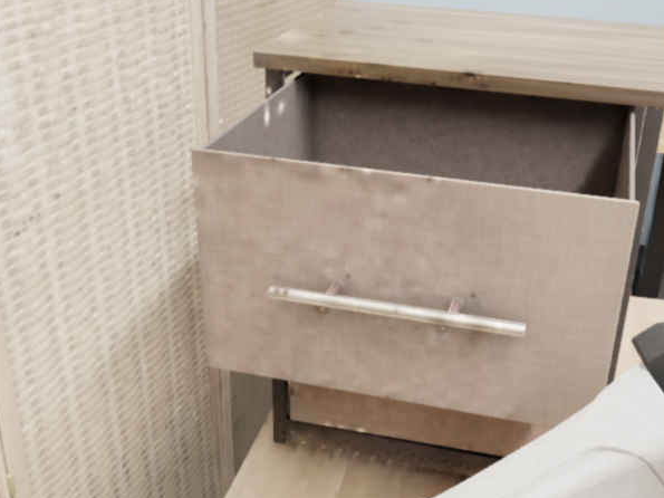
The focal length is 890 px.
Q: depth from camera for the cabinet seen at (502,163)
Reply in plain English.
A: Around 90.8 centimetres.
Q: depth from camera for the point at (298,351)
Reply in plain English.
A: Around 74.2 centimetres.
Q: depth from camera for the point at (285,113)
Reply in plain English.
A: Around 86.6 centimetres.
